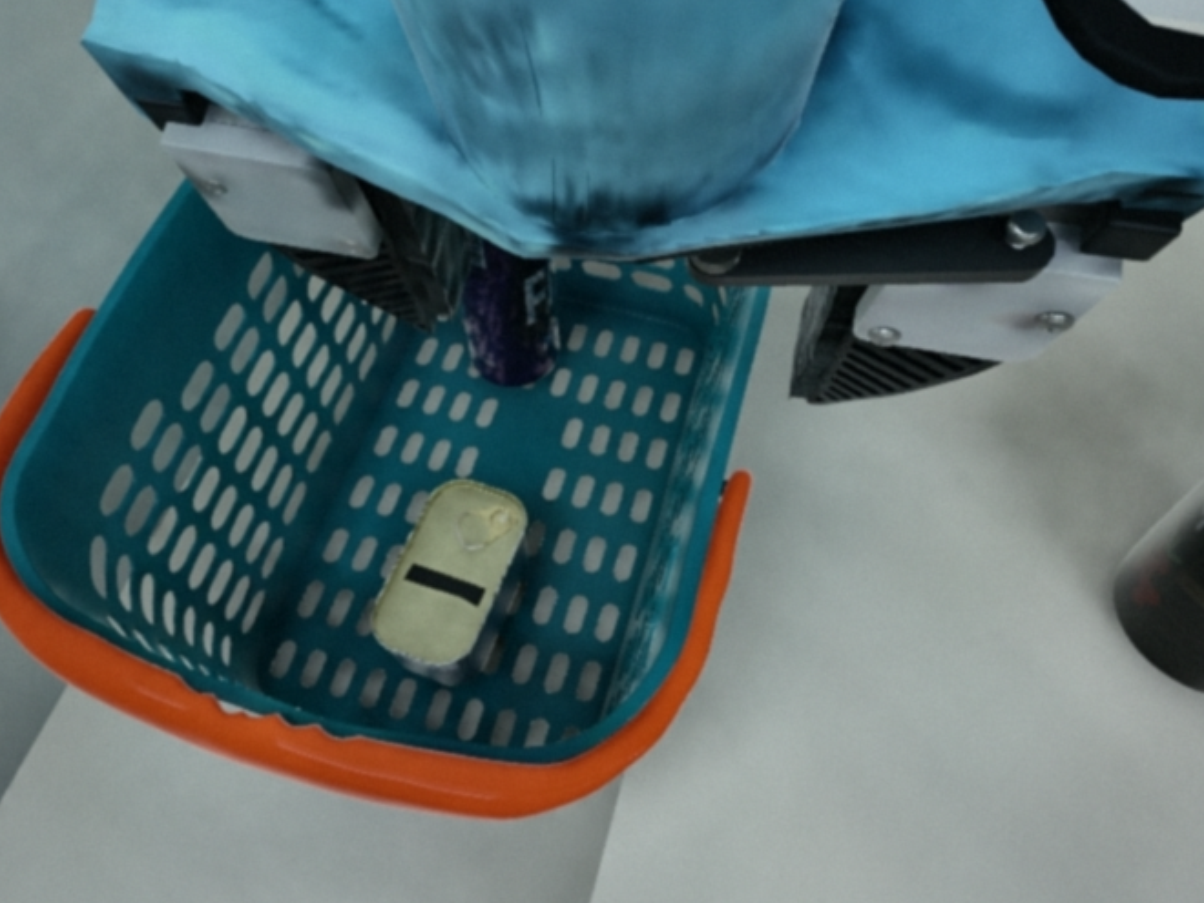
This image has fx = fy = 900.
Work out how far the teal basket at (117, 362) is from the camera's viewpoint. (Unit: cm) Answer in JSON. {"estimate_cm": 36.5}
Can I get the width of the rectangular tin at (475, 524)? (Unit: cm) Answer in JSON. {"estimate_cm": 6.8}
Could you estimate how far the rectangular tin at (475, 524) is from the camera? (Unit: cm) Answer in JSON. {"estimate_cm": 47.7}
